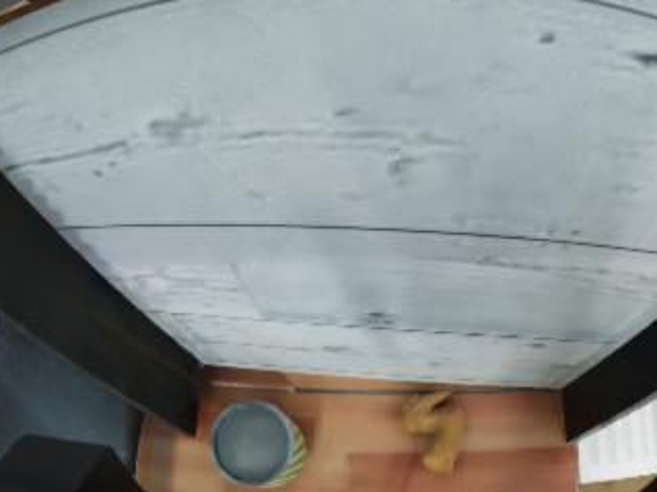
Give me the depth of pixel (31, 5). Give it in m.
0.100
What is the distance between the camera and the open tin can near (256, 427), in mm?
312
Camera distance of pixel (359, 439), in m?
0.344
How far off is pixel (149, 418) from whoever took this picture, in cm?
37.3
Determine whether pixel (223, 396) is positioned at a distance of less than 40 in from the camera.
yes
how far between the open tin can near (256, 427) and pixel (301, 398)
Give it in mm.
66
